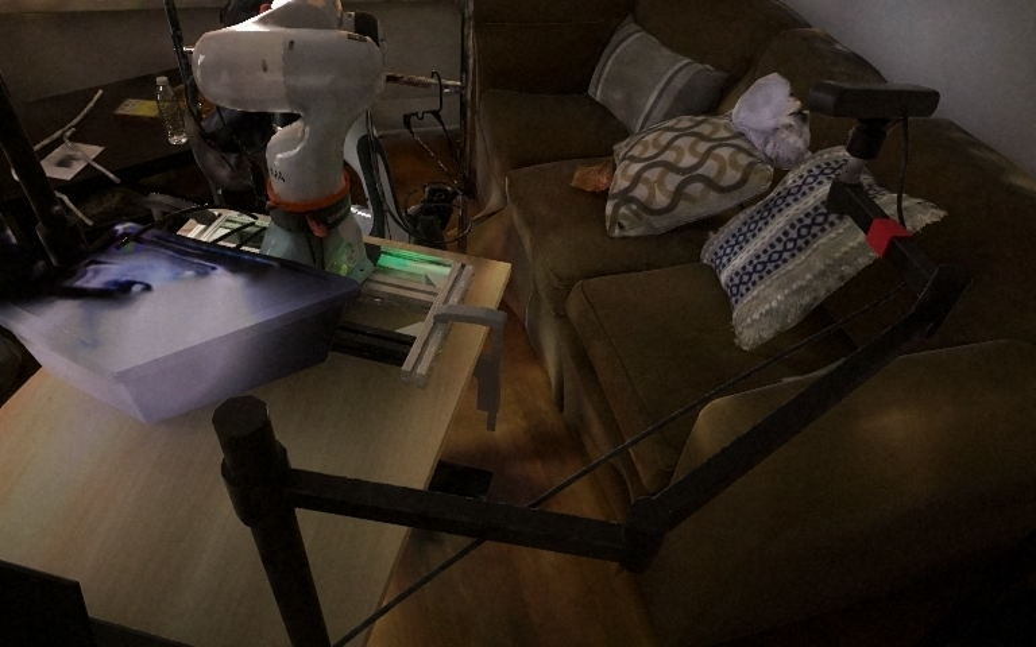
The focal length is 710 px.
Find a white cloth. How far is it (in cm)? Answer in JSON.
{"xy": [766, 117], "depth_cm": 184.2}
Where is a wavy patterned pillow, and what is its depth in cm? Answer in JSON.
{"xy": [679, 185], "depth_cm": 185.3}
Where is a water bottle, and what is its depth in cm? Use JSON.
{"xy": [178, 130], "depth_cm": 212.3}
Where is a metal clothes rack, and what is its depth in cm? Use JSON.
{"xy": [464, 120], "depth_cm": 170.2}
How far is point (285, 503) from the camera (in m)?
0.49
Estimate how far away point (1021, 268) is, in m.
1.41
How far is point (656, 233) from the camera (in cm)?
196.1
